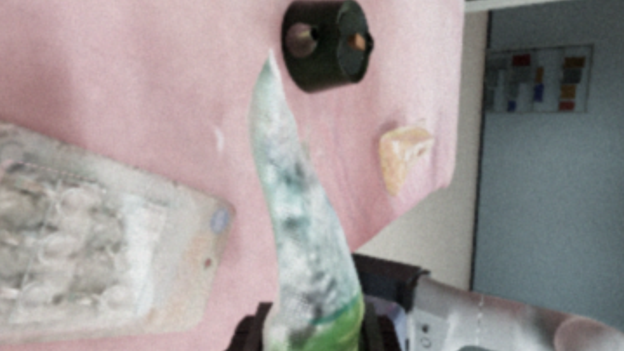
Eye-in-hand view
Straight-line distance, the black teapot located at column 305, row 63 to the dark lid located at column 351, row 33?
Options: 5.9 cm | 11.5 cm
5.9 cm
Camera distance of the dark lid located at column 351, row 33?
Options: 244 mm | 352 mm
352 mm
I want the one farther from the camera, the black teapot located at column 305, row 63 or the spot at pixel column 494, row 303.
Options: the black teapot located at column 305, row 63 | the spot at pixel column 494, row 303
the spot at pixel column 494, row 303
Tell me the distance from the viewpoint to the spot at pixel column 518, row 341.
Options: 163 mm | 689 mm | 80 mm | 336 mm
689 mm
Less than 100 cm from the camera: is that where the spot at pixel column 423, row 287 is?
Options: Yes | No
Yes
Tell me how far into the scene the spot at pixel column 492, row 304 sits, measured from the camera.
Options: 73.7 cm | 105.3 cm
73.7 cm
